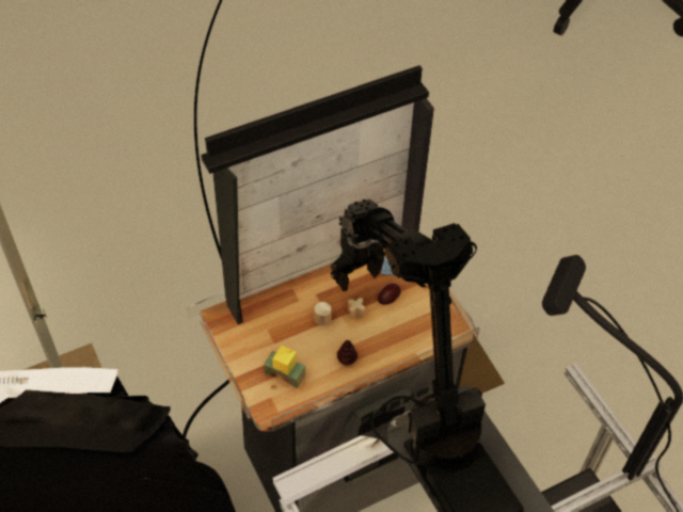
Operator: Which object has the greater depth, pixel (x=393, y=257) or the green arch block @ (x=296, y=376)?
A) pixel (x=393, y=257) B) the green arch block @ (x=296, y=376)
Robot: B
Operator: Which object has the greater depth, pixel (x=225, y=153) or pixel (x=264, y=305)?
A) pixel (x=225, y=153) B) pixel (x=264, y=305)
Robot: B
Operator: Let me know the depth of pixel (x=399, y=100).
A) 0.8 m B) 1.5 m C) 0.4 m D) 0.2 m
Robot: B
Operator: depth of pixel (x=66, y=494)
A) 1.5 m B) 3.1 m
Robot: A
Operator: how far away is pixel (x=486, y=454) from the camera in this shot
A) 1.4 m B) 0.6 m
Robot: A
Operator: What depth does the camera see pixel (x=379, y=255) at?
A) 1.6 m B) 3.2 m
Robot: A
